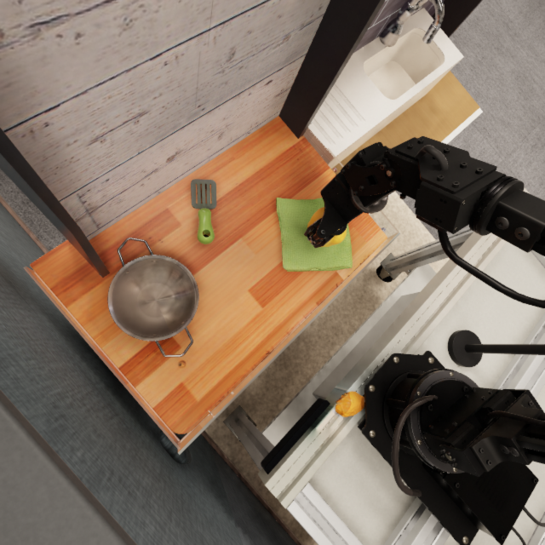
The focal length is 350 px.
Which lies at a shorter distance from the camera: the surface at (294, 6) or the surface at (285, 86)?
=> surface at (294, 6)
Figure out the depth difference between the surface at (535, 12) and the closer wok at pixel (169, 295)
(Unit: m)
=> 1.186
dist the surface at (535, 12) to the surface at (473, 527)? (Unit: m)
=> 2.156
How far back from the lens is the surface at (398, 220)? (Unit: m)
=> 1.192
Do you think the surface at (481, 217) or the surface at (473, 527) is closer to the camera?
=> surface at (481, 217)
